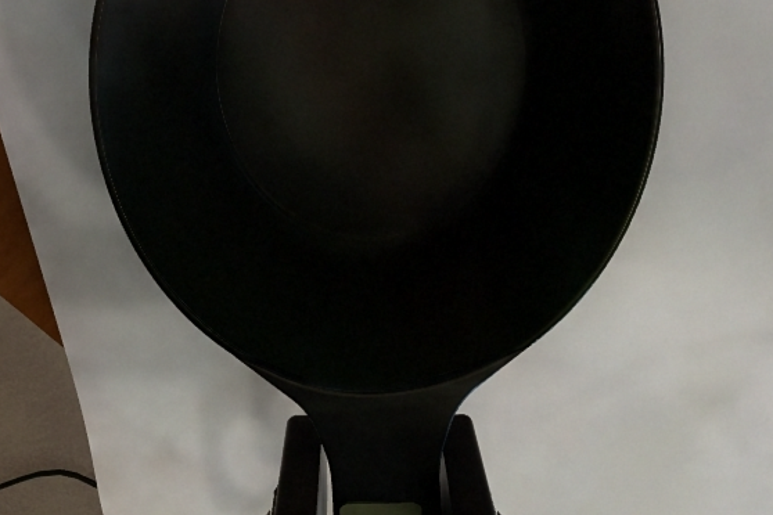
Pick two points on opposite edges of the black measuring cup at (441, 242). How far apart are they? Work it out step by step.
Actual size ≈ 7.4 cm
Endpoints: (130, 242), (620, 242)
Size in pixels = 620 − 130 = 490 px
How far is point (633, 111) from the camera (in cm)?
12.1
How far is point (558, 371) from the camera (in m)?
0.21
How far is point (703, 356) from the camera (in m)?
0.20
